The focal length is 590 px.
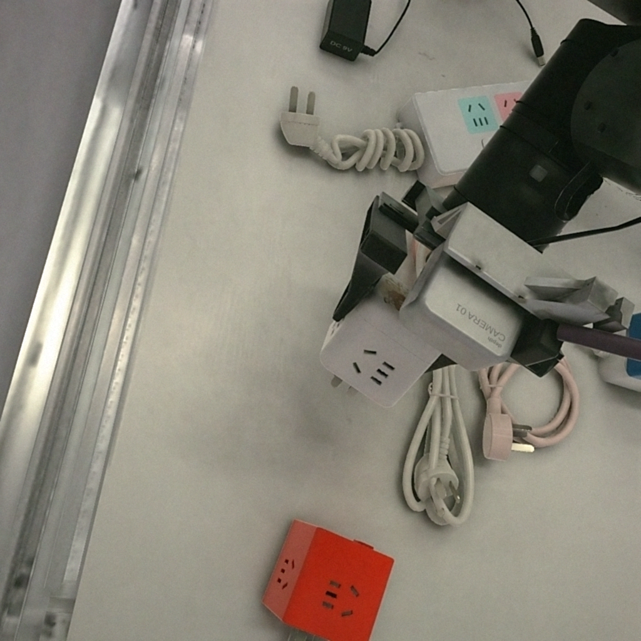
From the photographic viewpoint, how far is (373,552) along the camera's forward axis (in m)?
0.381

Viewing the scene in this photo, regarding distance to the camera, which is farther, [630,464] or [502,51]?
[502,51]

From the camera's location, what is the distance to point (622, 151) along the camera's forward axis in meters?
0.212

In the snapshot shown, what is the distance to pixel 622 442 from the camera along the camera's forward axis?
1.791 feet

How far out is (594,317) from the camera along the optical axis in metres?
0.200

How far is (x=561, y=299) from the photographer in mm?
210

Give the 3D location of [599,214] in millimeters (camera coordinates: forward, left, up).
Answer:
(598, -285, 108)

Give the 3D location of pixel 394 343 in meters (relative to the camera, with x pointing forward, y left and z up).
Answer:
(0.344, -0.044, -0.014)

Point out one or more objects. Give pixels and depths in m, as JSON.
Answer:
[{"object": "red plug adapter", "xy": [315, 601], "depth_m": 0.362}, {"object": "black plug", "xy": [343, 31], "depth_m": 0.503}, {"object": "long white power strip", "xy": [447, 126], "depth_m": 0.514}]

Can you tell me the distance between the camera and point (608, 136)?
21.9 cm

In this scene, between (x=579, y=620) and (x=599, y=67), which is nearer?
(x=599, y=67)

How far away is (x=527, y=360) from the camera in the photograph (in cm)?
22.4

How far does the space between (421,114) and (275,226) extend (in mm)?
165

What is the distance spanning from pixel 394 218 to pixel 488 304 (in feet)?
0.349

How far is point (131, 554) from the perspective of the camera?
387mm

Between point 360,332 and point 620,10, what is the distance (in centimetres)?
20.2

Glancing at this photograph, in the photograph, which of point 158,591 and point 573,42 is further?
point 158,591

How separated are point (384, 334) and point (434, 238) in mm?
88
